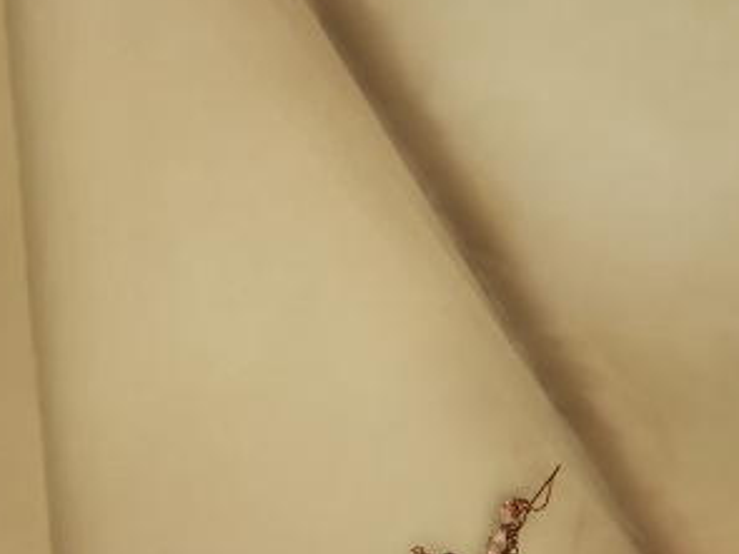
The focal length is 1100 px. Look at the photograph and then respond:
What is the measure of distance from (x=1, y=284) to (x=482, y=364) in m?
0.198

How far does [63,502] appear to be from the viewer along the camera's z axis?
31.4cm

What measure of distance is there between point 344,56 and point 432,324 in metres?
0.102

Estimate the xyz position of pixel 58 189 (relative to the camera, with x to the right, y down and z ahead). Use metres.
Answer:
(-0.088, -0.025, 0.303)

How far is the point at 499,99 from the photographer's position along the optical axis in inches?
12.68

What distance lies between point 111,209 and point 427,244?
0.123m

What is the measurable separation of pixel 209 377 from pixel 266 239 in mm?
47

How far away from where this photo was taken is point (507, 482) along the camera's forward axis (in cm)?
43.0

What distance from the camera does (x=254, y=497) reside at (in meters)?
0.356

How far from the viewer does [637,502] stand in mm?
455

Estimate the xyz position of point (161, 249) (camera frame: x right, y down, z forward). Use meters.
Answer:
(-0.062, -0.008, 0.325)

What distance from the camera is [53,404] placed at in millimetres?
308

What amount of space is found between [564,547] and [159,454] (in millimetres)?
196

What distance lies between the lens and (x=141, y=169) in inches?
12.53

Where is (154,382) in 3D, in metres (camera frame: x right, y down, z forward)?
(-0.065, 0.032, 0.328)

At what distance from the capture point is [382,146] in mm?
374

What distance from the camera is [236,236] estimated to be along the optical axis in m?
0.341

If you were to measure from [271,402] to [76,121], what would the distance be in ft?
0.367
